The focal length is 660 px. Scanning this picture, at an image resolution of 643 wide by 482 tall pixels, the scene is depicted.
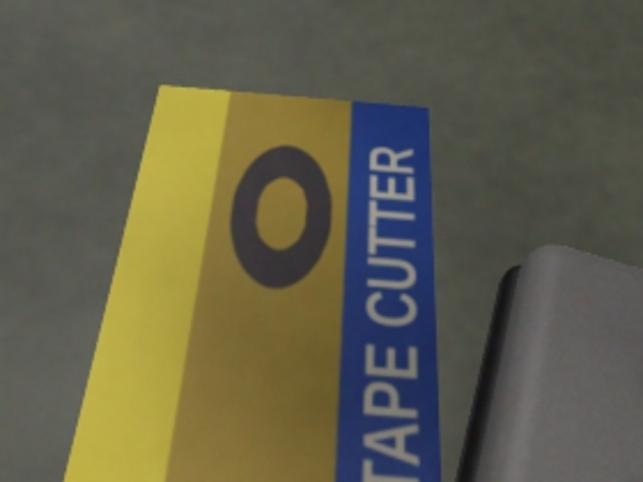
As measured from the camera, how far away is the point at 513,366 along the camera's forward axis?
75.3cm

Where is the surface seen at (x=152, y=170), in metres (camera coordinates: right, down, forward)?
(-0.048, -0.020, 0.187)

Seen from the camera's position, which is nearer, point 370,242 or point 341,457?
point 341,457

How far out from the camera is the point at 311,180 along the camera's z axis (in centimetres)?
18.9

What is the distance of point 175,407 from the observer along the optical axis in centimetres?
15.1

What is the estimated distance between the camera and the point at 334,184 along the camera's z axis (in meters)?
0.189

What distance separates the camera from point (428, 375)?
15.9 centimetres

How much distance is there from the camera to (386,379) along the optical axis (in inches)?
6.22

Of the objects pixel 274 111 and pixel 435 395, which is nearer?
pixel 435 395

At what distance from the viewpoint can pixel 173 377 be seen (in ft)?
0.507

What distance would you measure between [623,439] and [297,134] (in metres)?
0.646

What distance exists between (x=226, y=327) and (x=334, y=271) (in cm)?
3.2

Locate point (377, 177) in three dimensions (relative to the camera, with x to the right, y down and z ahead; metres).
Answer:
(0.016, -0.018, 0.191)

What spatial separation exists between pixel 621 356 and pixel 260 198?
2.245 feet

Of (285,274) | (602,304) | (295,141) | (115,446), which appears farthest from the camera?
(602,304)

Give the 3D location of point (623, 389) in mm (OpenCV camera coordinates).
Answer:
(334, 164, 729)

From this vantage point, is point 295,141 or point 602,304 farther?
point 602,304

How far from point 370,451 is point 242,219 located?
71 millimetres

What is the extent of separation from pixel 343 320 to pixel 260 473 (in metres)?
0.043

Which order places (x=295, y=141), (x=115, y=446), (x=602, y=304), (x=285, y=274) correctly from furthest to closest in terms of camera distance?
(x=602, y=304) > (x=295, y=141) > (x=285, y=274) > (x=115, y=446)

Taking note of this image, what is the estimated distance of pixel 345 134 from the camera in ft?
0.654

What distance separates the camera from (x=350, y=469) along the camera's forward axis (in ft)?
0.478

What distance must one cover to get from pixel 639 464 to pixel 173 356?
0.675m
